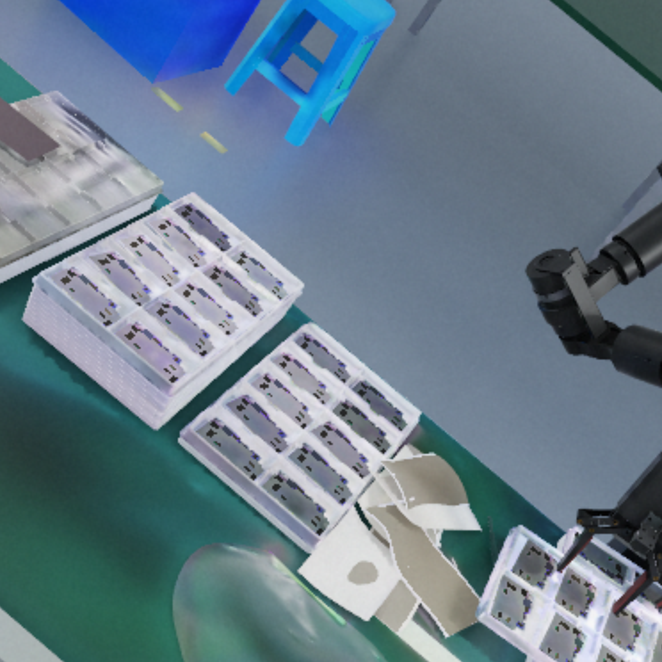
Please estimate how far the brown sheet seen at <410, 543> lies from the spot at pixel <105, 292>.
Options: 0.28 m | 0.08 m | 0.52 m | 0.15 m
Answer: 0.52 m
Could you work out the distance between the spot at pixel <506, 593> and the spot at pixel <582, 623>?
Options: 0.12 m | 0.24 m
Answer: 0.12 m
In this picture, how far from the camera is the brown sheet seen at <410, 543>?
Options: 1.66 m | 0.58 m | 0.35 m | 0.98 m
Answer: 1.66 m
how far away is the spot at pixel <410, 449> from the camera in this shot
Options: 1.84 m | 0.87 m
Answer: 1.84 m
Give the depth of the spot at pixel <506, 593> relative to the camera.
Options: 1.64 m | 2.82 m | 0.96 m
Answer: 1.64 m
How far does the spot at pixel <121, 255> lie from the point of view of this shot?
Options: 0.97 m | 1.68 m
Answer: 1.68 m
